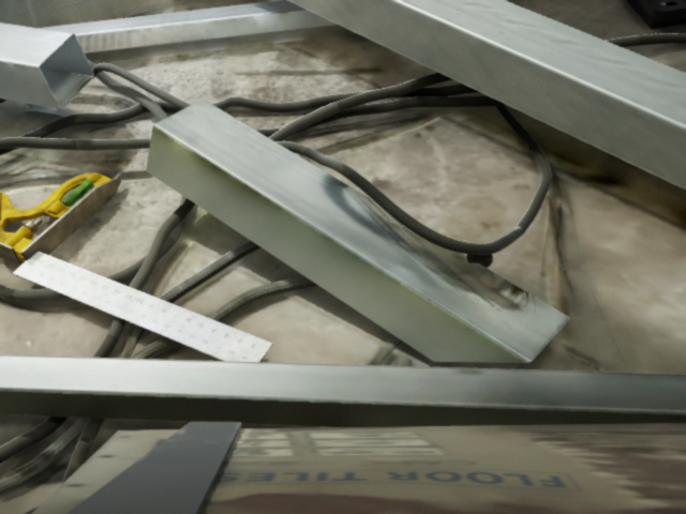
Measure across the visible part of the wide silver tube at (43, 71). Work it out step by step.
True span ~ 6.1 cm
Opposite edges: (38, 105), (50, 30)
Apparent span = sqrt((50 - 38)**2 + (105 - 30)**2) = 76 px
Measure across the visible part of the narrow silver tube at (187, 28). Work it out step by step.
True span ~ 2.8 cm
Opposite edges: (186, 10), (189, 40)
Apparent span = sqrt((189 - 186)**2 + (40 - 10)**2) = 30 px
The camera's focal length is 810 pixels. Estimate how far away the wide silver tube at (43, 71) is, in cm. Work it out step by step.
Depth = focal length * true span / apparent span = 810 * 6.1 / 76 = 65.0 cm
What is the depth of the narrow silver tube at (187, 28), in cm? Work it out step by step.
Depth = focal length * true span / apparent span = 810 * 2.8 / 30 = 75.6 cm
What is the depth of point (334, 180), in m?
0.54
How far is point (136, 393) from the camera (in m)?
0.46
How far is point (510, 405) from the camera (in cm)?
43.4
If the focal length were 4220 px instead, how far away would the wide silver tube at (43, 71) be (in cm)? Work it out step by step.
Depth = focal length * true span / apparent span = 4220 * 6.1 / 76 = 338.7 cm
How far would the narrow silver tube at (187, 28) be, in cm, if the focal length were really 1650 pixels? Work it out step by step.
Depth = focal length * true span / apparent span = 1650 * 2.8 / 30 = 154.0 cm
